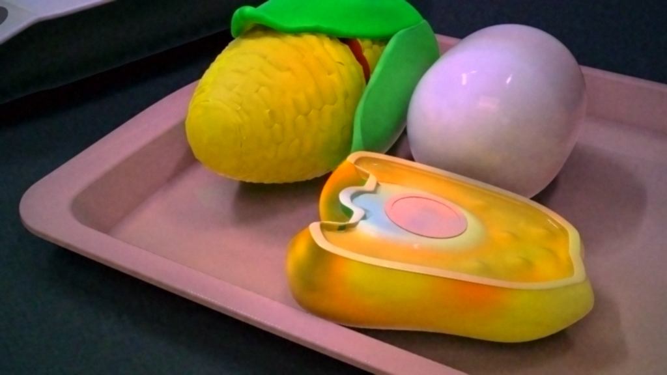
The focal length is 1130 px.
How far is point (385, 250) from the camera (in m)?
0.21
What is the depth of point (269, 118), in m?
0.25
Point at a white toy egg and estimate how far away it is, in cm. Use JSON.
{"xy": [509, 75], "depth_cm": 24.8}
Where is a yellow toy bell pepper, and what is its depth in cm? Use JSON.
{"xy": [429, 275], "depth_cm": 20.6}
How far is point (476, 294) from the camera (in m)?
0.21
